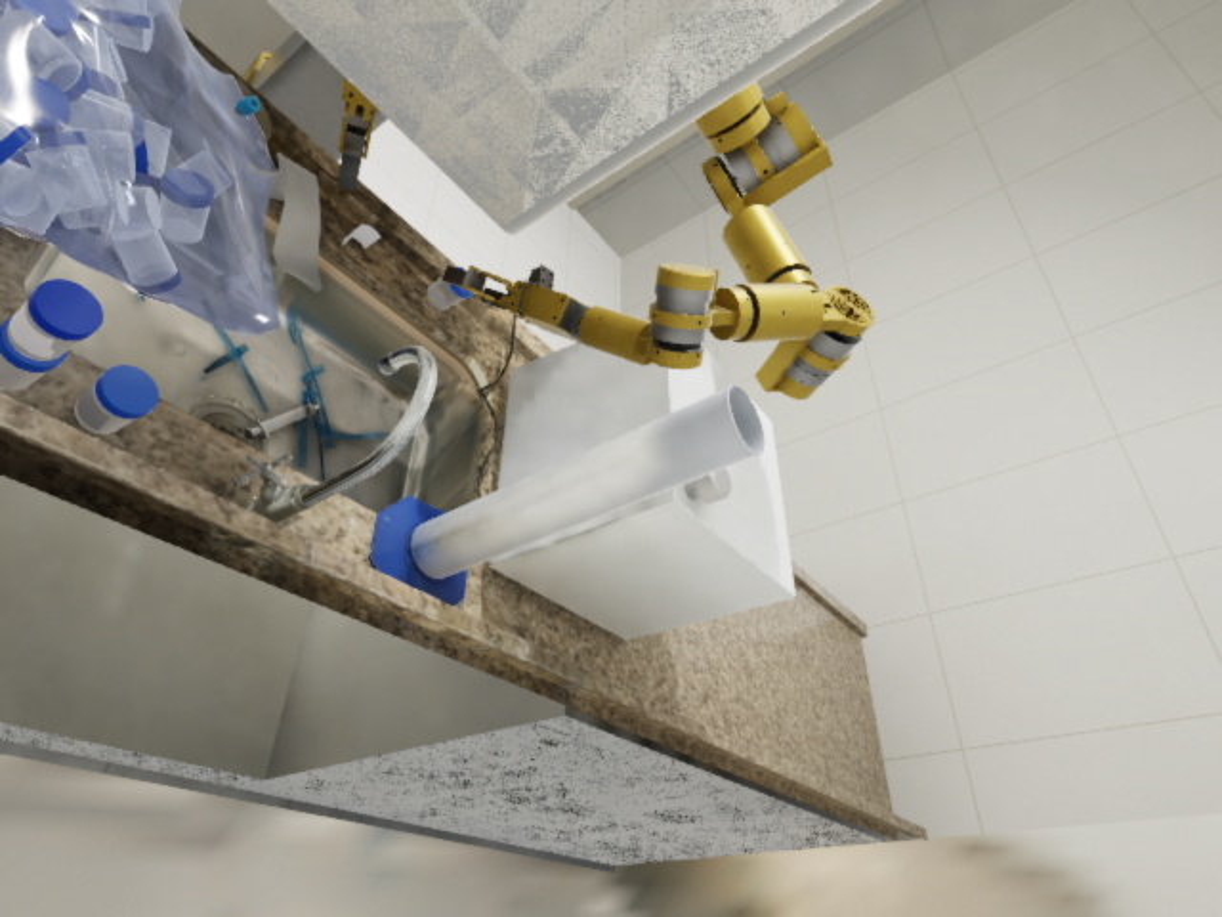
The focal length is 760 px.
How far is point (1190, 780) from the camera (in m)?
1.630
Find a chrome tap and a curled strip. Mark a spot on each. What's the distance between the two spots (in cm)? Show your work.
Chrome tap: at (293, 501), depth ~ 72.9 cm
Curled strip: at (291, 230), depth ~ 89.5 cm
Offset across the image ~ 31.7 cm
Depth offset = 89.5 - 72.9 = 16.6 cm
Straight-line distance = sqrt(offset across the image**2 + depth offset**2) = sqrt(31.7**2 + 16.6**2) = 35.8 cm
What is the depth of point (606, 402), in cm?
99.9
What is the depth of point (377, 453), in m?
0.678
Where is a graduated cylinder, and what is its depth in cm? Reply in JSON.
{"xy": [631, 472], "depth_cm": 73.0}
